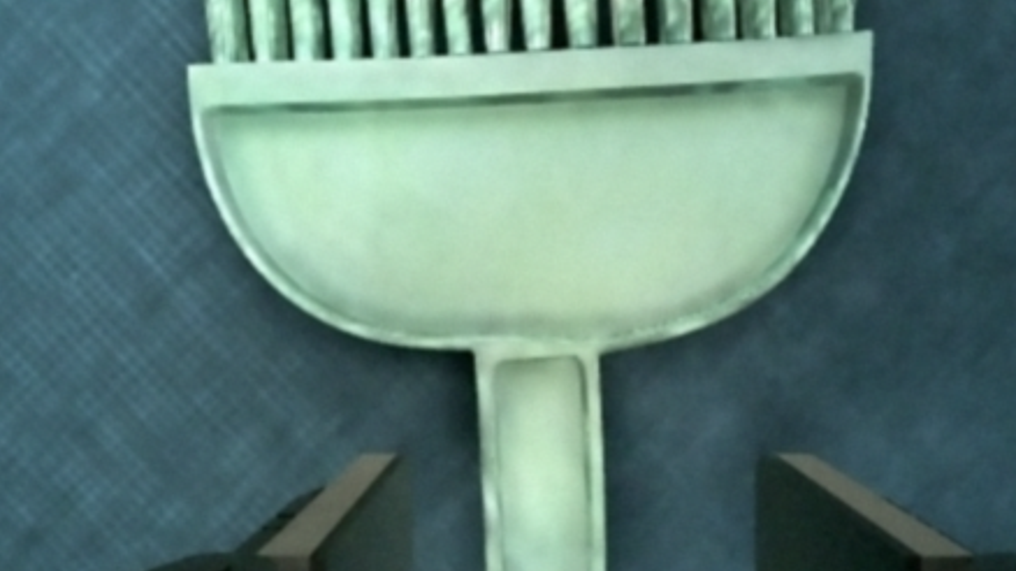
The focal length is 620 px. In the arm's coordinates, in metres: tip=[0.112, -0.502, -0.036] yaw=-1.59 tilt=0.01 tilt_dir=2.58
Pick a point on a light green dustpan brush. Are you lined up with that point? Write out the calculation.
Light green dustpan brush: pixel (434, 217)
Going straight down, the gripper lands at: (576, 477)
Gap right in the image ≈ -0.026 m
Gap up in the image ≈ 0.048 m
Image right, in the arm's axes = (cos(yaw), sin(yaw)) = (cos(-1.59), sin(-1.59)) = (-0.019, -1.000)
Image up, in the arm's axes = (-sin(yaw), cos(yaw)) = (1.000, -0.019)
Move = gap right × image right + gap up × image up = -0.026 × (-0.019, -1.000) + 0.048 × (1.000, -0.019) = (0.048, 0.025) m
New position = tip + move = (0.112, -0.502) + (0.048, 0.025) = (0.160, -0.477) m
Distance to move = √(0.048² + 0.025²) = 0.054 m
Lined up (within 0.02 m)? 0.054 ≥ 0.02, so no
